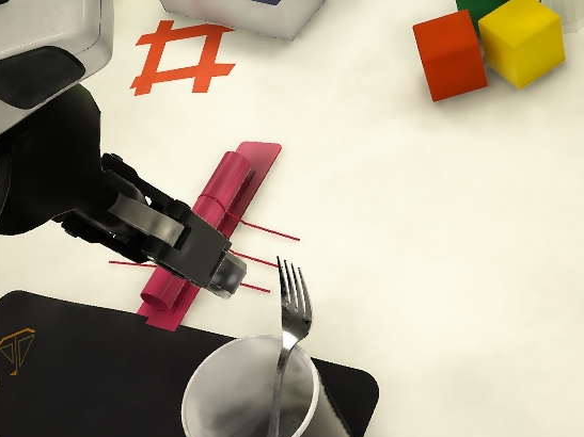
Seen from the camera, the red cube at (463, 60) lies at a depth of 780mm.
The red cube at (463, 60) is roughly 50mm across.
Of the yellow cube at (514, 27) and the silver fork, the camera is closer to the silver fork.
